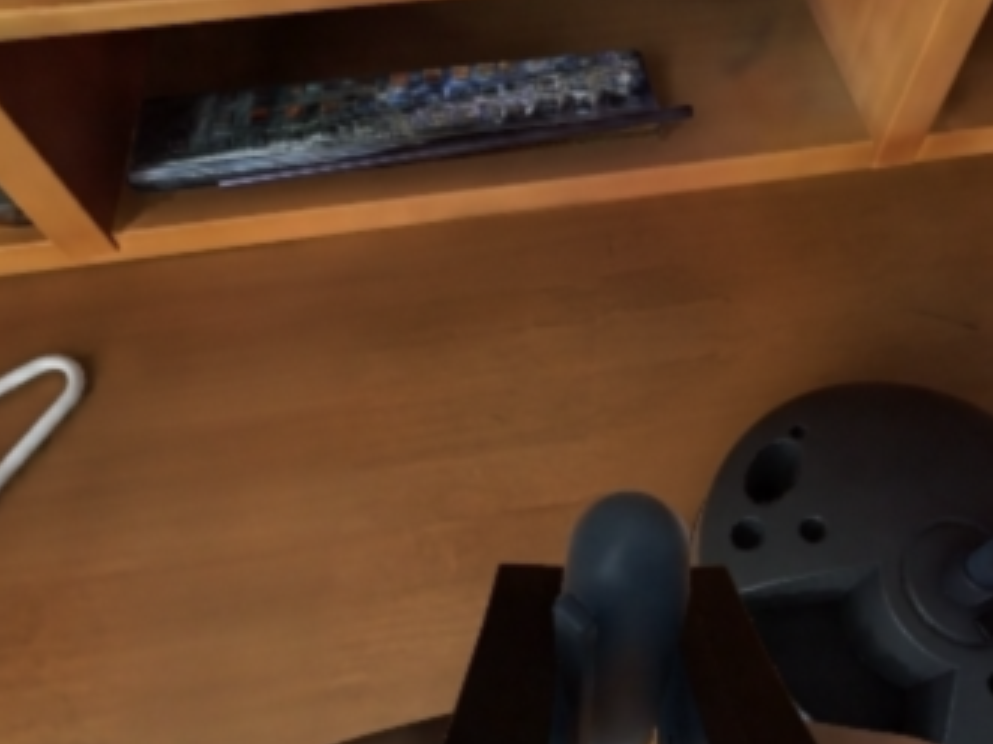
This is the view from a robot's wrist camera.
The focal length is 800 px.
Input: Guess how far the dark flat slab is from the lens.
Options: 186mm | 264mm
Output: 264mm
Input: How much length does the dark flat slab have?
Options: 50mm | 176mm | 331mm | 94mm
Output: 176mm
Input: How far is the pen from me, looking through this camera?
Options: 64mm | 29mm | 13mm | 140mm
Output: 64mm
